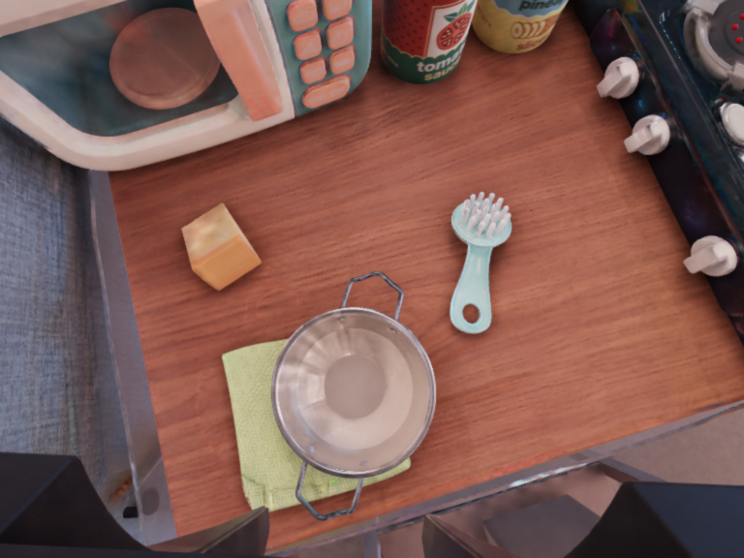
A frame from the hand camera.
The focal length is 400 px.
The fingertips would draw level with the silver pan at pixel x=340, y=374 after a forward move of 126 mm.
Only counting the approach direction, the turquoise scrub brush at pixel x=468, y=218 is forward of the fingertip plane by 175 mm.
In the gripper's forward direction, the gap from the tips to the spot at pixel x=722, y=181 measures 156 mm.
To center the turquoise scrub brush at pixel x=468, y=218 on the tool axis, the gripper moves 80 mm to the right and 74 mm up.
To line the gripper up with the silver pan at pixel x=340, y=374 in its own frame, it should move 8 mm to the left and 23 mm down.
